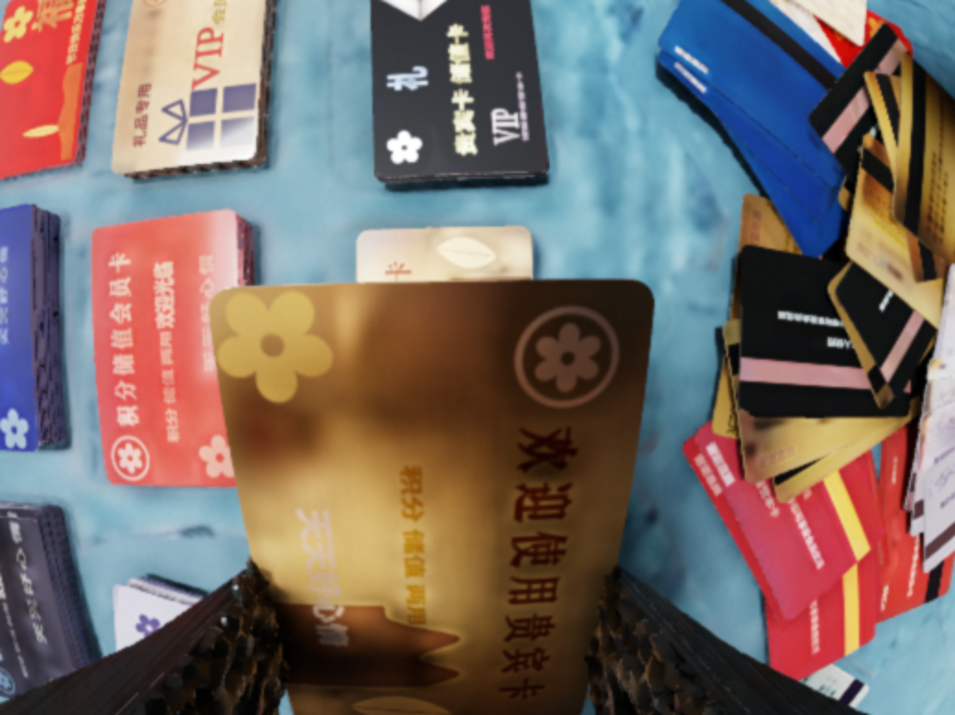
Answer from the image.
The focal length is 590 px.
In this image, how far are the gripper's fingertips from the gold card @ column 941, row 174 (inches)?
About 9.9 in straight-line.
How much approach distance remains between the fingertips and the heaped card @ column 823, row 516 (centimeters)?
I'd say 7.1 cm.
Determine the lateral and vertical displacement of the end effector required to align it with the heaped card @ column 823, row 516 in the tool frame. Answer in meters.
You'd move 0.139 m to the right and 0.050 m down.
